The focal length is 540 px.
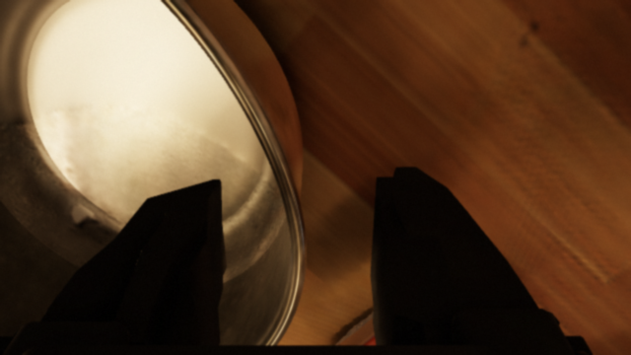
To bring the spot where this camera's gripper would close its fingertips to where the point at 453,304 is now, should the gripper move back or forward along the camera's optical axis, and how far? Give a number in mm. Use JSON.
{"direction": "back", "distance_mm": 35}

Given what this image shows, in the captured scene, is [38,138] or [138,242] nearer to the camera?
[138,242]

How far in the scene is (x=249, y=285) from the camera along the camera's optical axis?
142mm

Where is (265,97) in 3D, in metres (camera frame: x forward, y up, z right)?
(0.105, 0.016, -0.010)

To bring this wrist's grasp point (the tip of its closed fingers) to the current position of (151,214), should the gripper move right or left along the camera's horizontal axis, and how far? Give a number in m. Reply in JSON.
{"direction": "left", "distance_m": 0.023}

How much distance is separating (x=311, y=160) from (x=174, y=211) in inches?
2.58

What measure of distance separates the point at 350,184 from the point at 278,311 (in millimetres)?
46

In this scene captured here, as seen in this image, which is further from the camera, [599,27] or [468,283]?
[599,27]

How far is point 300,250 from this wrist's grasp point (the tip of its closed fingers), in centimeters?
0.5

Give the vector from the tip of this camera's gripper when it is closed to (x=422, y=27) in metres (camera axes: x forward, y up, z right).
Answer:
(0.025, 0.045, 0.028)

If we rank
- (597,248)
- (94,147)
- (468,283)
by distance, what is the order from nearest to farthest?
(468,283) → (597,248) → (94,147)

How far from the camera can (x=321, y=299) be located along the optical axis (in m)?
0.168

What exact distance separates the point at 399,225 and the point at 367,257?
7.8 cm

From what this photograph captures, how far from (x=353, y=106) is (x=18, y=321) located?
110mm

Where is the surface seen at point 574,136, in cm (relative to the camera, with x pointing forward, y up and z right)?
(12.7, 1.0, 6.1)

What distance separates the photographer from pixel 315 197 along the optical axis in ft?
0.498

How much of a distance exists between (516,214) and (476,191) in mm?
12

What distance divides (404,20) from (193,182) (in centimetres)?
7.7

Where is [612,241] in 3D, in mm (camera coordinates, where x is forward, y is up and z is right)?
(137, -16, 76)

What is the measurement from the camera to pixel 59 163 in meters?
0.167

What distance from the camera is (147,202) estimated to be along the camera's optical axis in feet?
0.287

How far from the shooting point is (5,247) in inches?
6.21

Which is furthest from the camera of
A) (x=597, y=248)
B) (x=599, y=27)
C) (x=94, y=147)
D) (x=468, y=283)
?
(x=94, y=147)

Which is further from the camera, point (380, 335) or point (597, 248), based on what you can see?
point (597, 248)

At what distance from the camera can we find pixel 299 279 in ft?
0.346

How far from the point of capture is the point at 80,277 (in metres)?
0.072

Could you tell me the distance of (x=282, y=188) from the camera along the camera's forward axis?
97mm
